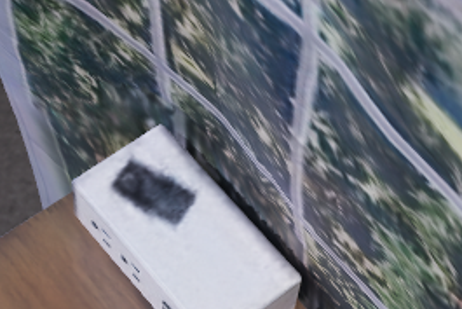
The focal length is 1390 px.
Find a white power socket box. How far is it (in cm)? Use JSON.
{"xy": [131, 213], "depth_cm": 85.8}
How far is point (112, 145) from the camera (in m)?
1.021
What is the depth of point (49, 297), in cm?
87.5
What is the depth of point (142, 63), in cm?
88.9
